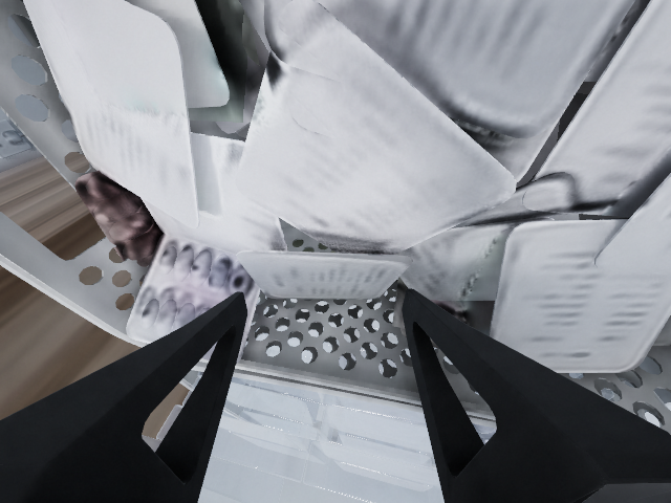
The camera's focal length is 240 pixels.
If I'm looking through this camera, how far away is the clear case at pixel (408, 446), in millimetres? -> About 116 millimetres.
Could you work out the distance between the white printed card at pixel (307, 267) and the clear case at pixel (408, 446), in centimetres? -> About 10.2 centimetres.
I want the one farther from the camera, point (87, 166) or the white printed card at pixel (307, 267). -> Point (87, 166).
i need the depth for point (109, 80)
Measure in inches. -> About 2.9 inches.
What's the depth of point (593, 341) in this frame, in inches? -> About 3.8 inches.
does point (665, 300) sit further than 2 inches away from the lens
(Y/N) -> Y.
